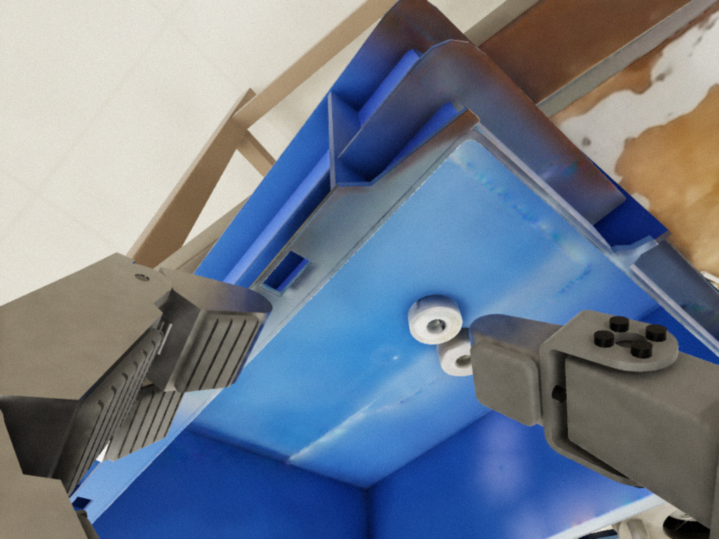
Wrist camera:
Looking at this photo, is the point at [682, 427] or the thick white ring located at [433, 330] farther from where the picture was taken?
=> The thick white ring located at [433, 330]
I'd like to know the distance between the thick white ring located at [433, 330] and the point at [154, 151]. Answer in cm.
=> 101.7 cm
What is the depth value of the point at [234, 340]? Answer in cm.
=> 10.6 cm
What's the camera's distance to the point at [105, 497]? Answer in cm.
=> 25.3 cm
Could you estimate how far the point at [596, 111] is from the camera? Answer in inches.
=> 9.7 in
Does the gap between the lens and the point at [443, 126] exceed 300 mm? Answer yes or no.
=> No
